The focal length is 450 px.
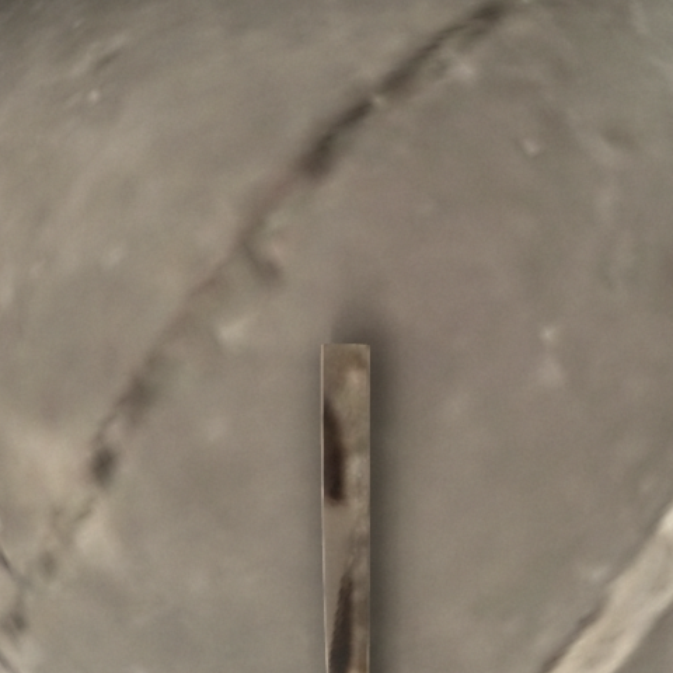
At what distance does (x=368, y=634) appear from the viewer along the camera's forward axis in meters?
0.091

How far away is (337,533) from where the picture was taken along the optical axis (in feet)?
0.307

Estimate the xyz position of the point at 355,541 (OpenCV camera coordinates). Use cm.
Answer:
(0.4, 4.6, 9.3)

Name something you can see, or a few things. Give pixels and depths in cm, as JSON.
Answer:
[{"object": "long thin bar", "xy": [345, 523], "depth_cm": 9.4}]

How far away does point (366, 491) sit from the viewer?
0.312 ft

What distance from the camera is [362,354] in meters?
0.099

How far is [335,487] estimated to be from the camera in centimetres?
9.5

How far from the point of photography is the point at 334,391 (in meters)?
0.098

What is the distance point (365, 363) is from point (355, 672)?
0.250 ft

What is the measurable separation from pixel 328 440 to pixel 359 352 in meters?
0.020

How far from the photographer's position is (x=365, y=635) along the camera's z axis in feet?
0.296

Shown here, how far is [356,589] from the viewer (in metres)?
0.091

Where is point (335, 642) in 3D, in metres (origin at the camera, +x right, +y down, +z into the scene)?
(-0.001, 0.072, 0.090)
